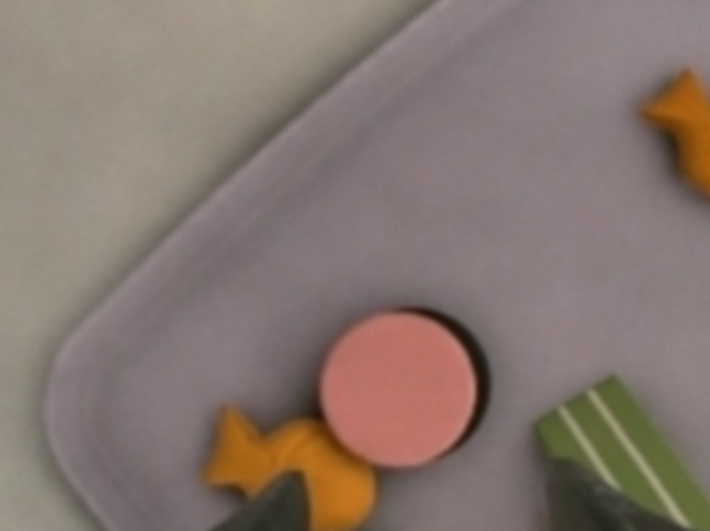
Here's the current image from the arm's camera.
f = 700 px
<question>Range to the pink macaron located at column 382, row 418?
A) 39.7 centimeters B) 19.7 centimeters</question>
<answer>B</answer>
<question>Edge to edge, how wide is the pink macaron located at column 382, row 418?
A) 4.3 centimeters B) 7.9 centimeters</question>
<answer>A</answer>
